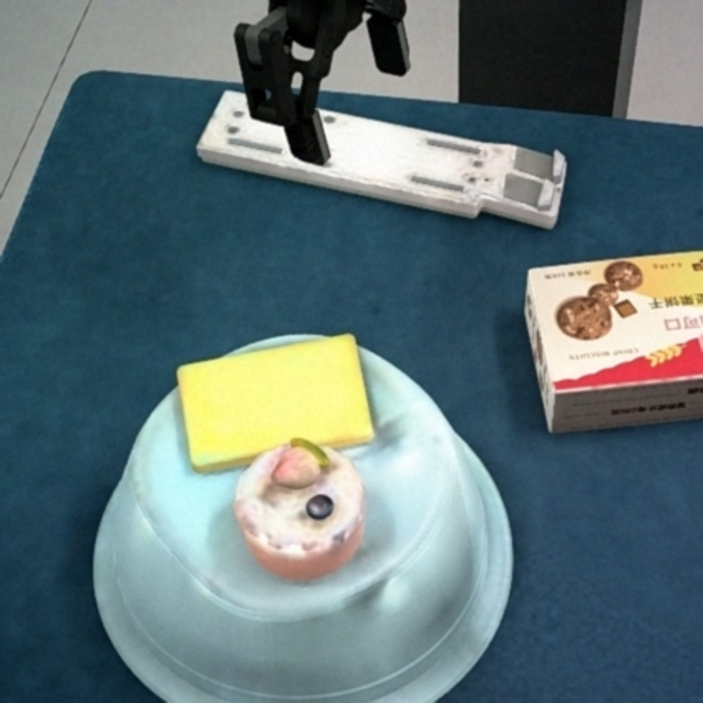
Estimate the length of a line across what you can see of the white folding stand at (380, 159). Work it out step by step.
True size ≈ 27.0 cm
Opposite edges: (206, 128), (561, 192)
Apparent size = √((561 - 206)² + (192 - 128)²) = 361 px
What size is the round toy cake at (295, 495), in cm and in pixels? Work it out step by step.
True size ≈ 7.2 cm
Opposite edges: (273, 449), (333, 571)
Apparent size = √((333 - 273)² + (571 - 449)²) = 136 px
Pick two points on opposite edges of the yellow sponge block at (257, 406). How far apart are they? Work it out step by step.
True size ≈ 10.4 cm
Opposite edges: (184, 421), (363, 386)
Apparent size = √((363 - 184)² + (421 - 386)²) = 182 px
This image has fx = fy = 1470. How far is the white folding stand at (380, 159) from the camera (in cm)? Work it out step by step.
Distance from the camera = focal length × true size / apparent size = 1470 × 27.0 / 361 = 109.9 cm
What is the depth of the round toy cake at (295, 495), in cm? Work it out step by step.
Distance from the camera = focal length × true size / apparent size = 1470 × 7.2 / 136 = 77.8 cm
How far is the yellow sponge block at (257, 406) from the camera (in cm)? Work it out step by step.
Distance from the camera = focal length × true size / apparent size = 1470 × 10.4 / 182 = 84.0 cm
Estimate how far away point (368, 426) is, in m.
0.822
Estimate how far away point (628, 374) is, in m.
0.910
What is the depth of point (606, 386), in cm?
90.6
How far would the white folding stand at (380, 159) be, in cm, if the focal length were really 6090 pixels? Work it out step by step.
Distance from the camera = focal length × true size / apparent size = 6090 × 27.0 / 361 = 455.5 cm
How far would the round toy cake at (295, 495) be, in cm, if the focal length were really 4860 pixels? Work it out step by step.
Distance from the camera = focal length × true size / apparent size = 4860 × 7.2 / 136 = 257.3 cm
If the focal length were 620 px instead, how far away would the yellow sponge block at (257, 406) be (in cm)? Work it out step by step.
Distance from the camera = focal length × true size / apparent size = 620 × 10.4 / 182 = 35.4 cm
